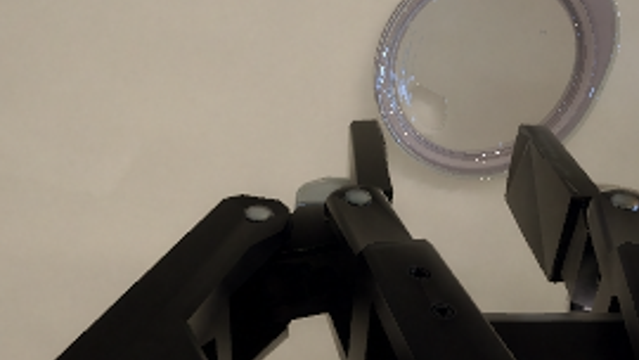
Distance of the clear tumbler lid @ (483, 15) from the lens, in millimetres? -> It's about 232 millimetres away.
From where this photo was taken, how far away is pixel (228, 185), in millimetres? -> The depth is 268 millimetres.
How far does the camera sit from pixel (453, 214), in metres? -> Somewhere near 0.28 metres.
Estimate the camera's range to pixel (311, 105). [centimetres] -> Somewhere near 25 centimetres.
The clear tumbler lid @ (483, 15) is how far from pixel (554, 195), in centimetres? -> That's roughly 11 centimetres.
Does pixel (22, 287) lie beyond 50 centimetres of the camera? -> no
